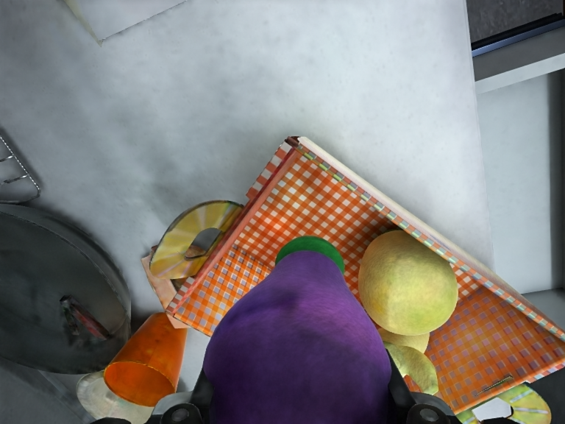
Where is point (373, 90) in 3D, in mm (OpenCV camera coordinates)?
(70, -94, 283)

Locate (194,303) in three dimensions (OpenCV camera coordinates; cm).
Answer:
(-7.5, 7.8, 31.1)

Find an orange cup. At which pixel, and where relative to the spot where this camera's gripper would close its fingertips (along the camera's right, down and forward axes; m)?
(157, 373), offset (-0.156, 0.128, 0.277)

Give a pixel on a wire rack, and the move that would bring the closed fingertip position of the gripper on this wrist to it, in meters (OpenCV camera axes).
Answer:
[26,200], offset (-0.261, -0.076, 0.204)

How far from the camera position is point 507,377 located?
0.959 ft

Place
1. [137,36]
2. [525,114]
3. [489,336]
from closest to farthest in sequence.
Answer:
[137,36] → [489,336] → [525,114]

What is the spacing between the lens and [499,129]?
17.45 inches

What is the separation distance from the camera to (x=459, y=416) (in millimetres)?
321

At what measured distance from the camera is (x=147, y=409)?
21.47 inches

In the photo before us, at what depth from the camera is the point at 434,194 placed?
0.322m

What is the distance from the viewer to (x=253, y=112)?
30.3cm

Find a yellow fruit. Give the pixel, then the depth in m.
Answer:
[396, 303], 0.258 m

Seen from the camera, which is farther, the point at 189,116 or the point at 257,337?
the point at 189,116

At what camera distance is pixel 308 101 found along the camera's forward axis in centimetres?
29.3

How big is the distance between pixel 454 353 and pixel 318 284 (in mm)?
267

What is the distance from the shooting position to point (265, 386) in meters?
0.115

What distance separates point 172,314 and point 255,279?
0.089 m

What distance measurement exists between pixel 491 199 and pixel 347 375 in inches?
18.21

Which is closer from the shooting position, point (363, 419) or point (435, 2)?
point (363, 419)

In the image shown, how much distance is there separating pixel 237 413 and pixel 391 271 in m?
0.171
